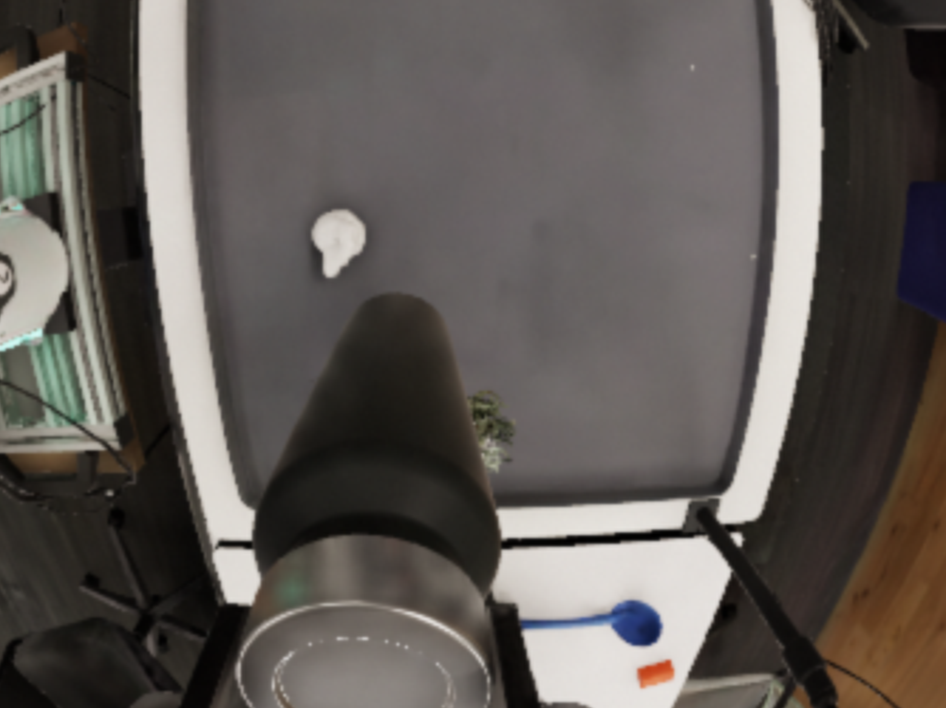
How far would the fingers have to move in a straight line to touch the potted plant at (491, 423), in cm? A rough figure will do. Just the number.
35
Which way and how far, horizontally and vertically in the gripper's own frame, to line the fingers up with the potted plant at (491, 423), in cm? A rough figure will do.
right by 8 and down by 9
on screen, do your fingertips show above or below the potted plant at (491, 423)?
below
